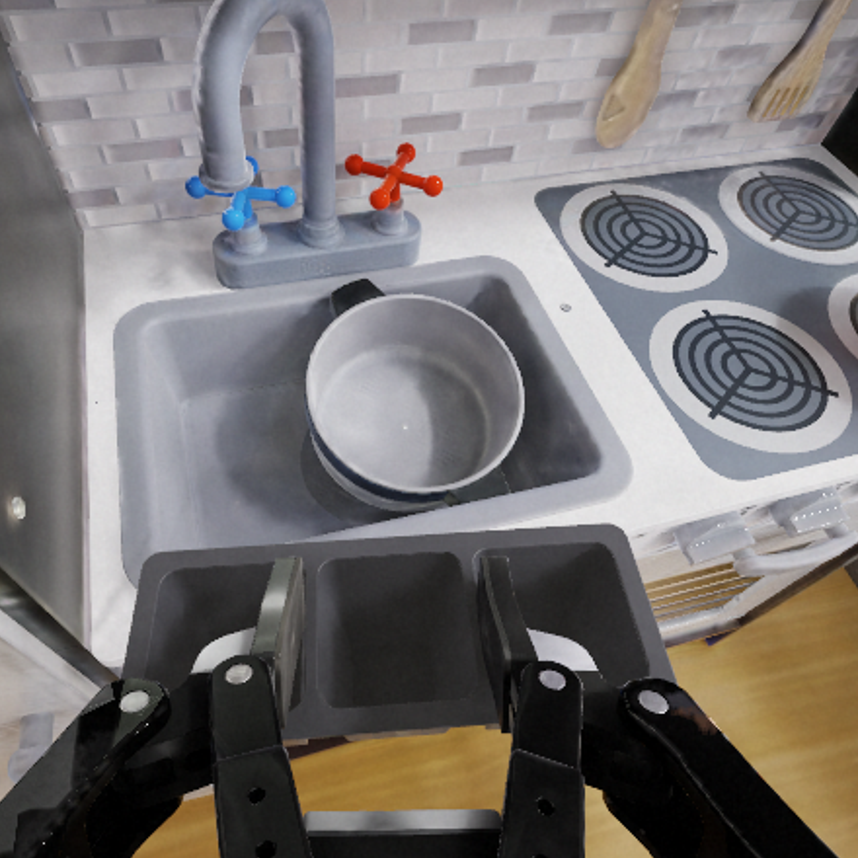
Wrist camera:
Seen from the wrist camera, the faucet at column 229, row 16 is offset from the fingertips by 0.063 metres to the left.
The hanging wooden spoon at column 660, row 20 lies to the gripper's right.
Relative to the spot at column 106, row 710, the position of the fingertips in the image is higher.
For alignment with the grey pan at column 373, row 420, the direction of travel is left.
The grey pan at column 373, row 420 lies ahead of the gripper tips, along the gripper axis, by 0.236 metres.
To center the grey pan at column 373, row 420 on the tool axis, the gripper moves 0.012 metres to the left and 0.051 metres down.
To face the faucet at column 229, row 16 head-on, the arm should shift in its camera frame up.
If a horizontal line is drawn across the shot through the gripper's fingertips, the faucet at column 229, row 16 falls above it.
